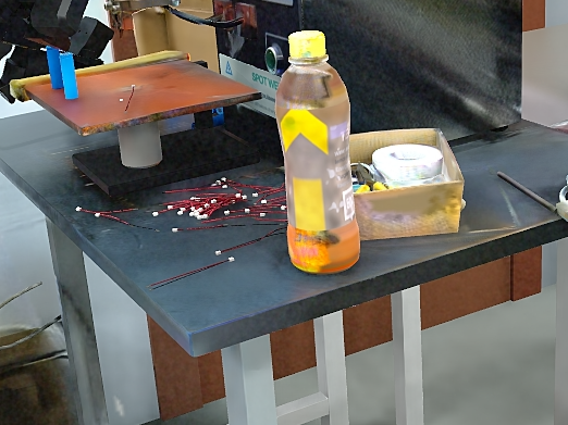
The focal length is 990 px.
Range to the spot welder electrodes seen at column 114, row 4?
1.091 meters
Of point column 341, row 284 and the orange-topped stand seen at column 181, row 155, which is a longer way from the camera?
The orange-topped stand seen at column 181, row 155
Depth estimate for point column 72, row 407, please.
1.716 meters
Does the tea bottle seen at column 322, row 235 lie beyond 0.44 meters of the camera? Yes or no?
Yes
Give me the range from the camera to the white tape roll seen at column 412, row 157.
1.063 meters
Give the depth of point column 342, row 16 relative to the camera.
1.057 meters
